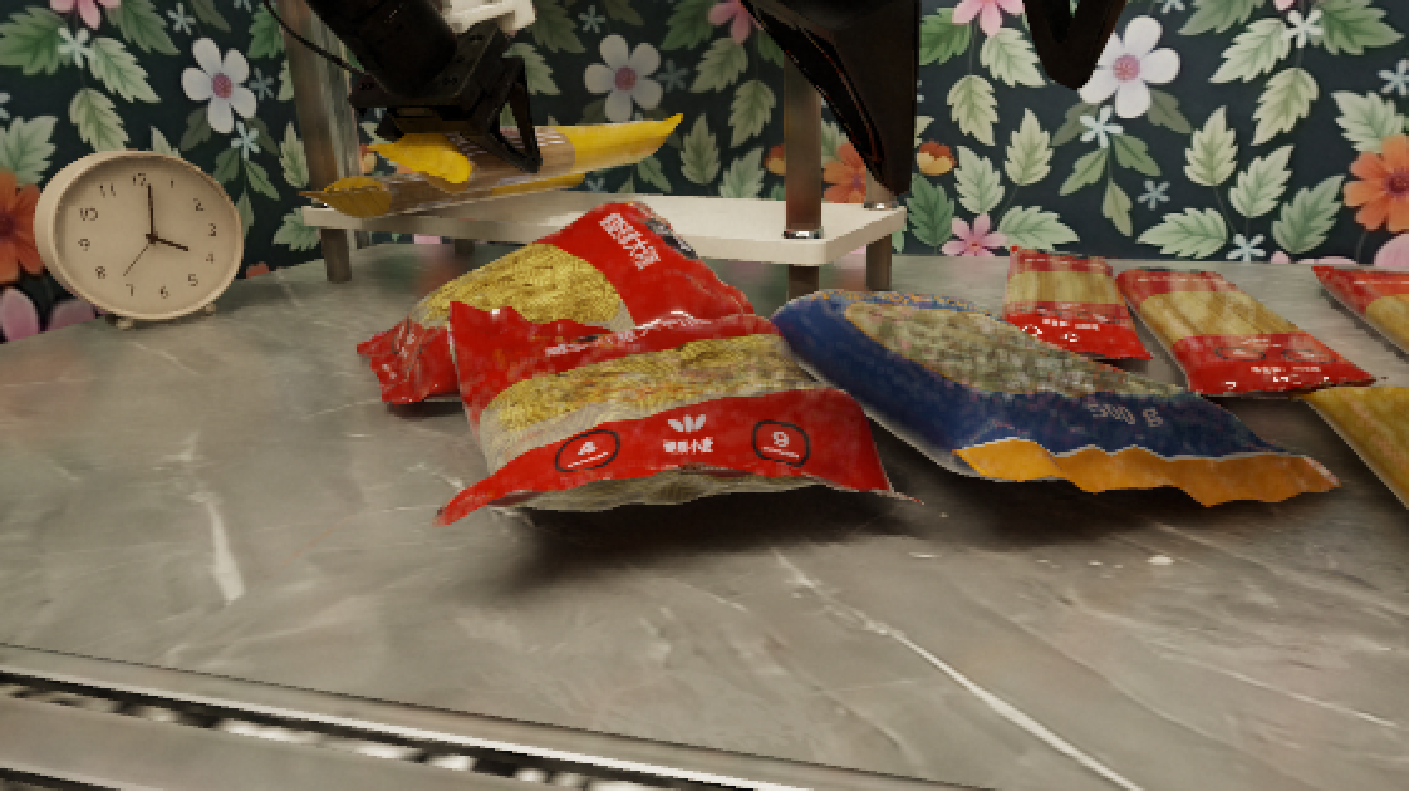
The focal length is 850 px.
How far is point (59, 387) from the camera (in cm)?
49.7
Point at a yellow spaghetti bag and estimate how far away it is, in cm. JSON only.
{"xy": [561, 154], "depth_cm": 64.8}
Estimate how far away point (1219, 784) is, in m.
0.20
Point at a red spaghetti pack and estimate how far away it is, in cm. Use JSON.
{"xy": [1400, 302], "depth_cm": 54.9}
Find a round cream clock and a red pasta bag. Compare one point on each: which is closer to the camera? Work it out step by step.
Round cream clock: pixel (149, 229), depth ≈ 61.9 cm
Red pasta bag: pixel (553, 448), depth ≈ 28.7 cm
Comparison: 28.7 < 61.9
Answer: red pasta bag
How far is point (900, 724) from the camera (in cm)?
22.1
